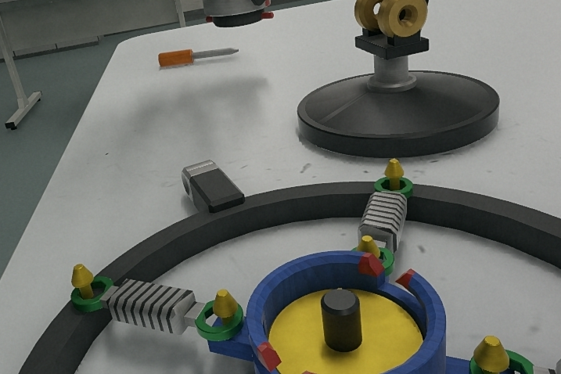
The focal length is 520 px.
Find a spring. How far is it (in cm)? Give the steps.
Position in the image: (169, 314)
Opposite edges: (153, 329), (161, 284)
Apparent size = sqrt((161 - 153)**2 + (329 - 284)**2) = 46 px
Physical size ~ 1.7 cm
Depth = focal length * physical size / apparent size = 520 * 1.7 / 46 = 19.2 cm
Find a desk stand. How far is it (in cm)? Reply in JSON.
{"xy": [435, 121], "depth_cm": 31.4}
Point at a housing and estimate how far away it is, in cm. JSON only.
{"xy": [354, 273], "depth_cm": 18.7}
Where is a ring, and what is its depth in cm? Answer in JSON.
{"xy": [243, 214], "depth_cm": 26.3}
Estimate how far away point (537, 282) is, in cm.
20.4
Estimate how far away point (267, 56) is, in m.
0.587
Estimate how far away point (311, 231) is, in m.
0.262
